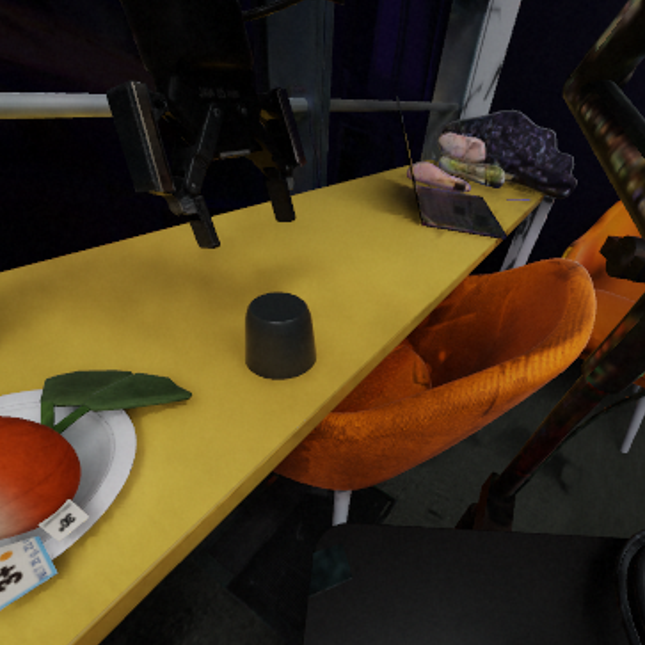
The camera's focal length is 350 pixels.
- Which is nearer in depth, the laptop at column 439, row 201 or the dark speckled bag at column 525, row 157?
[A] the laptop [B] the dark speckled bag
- [A]
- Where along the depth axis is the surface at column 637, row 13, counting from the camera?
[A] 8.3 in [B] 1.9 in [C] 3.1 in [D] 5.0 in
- [A]
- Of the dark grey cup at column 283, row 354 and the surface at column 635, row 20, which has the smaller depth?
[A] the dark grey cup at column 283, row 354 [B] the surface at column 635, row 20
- [B]
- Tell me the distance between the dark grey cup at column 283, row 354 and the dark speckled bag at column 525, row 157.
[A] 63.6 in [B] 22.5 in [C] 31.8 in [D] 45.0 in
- [D]
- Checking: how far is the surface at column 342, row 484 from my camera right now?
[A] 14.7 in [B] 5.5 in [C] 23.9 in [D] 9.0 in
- [C]
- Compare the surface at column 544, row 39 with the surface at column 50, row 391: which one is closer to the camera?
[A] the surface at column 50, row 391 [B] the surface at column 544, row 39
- [A]
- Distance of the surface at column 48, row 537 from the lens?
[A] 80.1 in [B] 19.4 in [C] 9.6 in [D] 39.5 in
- [C]
